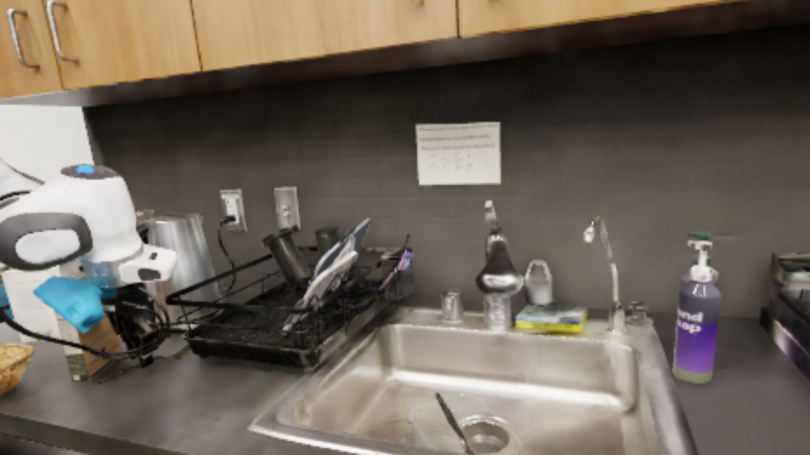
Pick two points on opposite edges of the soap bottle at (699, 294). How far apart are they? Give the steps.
Actual size ≈ 20.6 cm
Edge pixels: (691, 383), (705, 242)
Size in pixels = √((705 − 691)² + (383 − 242)²) = 142 px
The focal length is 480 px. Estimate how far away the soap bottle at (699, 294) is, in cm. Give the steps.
Depth = focal length × actual size / size in pixels = 480 × 20.6 / 142 = 69.6 cm
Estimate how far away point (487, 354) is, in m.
0.934
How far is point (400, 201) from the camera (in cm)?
108.6
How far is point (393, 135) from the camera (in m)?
1.052
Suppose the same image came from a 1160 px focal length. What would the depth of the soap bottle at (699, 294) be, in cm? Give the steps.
Depth = focal length × actual size / size in pixels = 1160 × 20.6 / 142 = 168.3 cm
